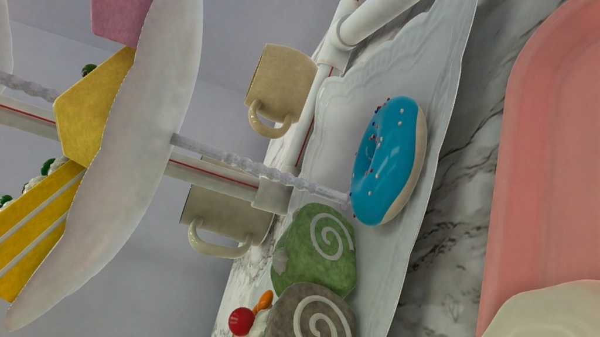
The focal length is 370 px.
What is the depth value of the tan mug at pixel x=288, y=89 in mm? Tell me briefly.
Roughly 459mm from the viewpoint.
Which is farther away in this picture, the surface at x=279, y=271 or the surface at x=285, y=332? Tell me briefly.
Farther: the surface at x=279, y=271
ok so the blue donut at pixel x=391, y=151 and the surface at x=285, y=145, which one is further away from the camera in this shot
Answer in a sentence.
It's the surface at x=285, y=145.
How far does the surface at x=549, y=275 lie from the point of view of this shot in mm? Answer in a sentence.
It's about 105mm away.
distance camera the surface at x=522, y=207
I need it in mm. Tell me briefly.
114mm or so.
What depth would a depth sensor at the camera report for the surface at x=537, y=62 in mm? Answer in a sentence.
Its depth is about 126mm.
